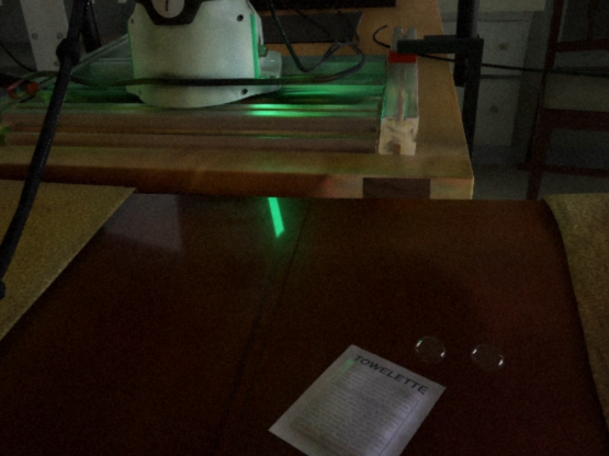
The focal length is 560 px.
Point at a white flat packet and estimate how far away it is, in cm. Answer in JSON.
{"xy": [371, 409], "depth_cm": 30.2}
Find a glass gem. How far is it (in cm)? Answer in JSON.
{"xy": [488, 363], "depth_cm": 32.0}
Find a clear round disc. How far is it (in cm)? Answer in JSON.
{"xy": [425, 352], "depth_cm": 33.1}
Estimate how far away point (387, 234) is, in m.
0.459
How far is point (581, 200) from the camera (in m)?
0.469
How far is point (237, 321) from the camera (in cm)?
37.9
